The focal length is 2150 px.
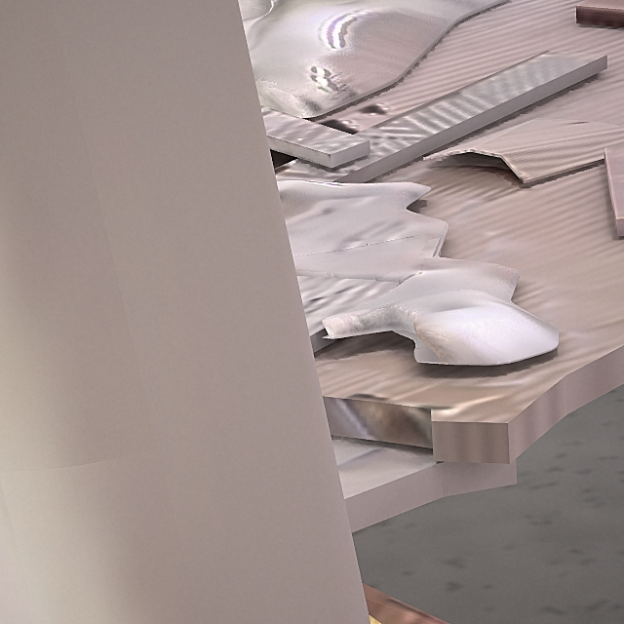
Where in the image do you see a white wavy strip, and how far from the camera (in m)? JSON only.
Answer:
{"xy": [348, 230], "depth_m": 1.008}

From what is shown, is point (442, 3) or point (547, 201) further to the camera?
point (442, 3)

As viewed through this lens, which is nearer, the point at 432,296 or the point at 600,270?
the point at 432,296

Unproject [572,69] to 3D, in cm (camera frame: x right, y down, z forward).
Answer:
(14.7, -13.6, 120.7)

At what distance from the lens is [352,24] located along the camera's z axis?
1247 mm

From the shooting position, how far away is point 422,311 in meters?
0.862

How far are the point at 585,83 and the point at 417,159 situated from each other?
146 mm

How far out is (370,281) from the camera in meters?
0.945

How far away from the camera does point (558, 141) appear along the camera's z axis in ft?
3.661

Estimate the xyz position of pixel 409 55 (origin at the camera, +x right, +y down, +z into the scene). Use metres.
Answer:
(0.057, -0.150, 1.257)

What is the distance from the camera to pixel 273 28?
1.233 m

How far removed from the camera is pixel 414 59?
1.258 meters

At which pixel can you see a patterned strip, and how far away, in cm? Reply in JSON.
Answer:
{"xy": [446, 127], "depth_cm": 113.7}

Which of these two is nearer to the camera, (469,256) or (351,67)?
(469,256)

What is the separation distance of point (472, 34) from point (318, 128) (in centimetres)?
22.0

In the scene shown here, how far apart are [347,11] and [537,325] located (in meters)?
0.451

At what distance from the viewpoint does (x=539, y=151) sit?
1101 mm

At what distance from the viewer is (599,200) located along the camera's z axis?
3.429 feet

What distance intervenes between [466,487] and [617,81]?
47.2 cm
